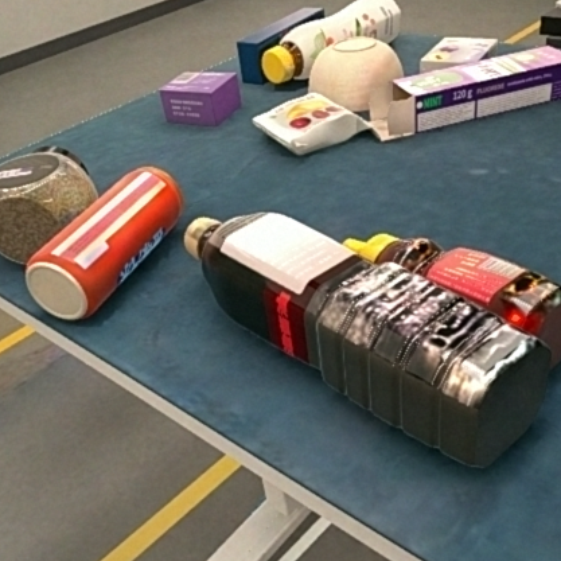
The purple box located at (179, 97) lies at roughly 0.77 meters from the camera.
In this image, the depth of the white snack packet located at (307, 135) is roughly 0.67 meters.
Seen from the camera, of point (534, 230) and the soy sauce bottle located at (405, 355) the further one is point (534, 230).
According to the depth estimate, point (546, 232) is 0.51 meters from the camera.
